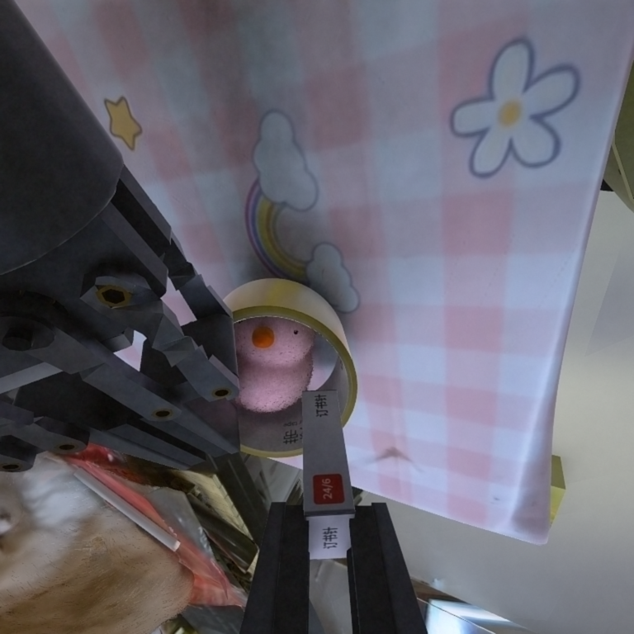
The horizontal and vertical correction to target the yellow tape roll located at <301, 306> is 11 mm left and 55 mm up.
Looking down the gripper's axis, the fingertips are behind the thin white stick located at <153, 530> by 214 mm.
The approach-axis offset between the TCP and the yellow tape roll located at <301, 306> is 68 mm.
The lateral offset of the thin white stick from the gripper fingertips is 210 mm left.
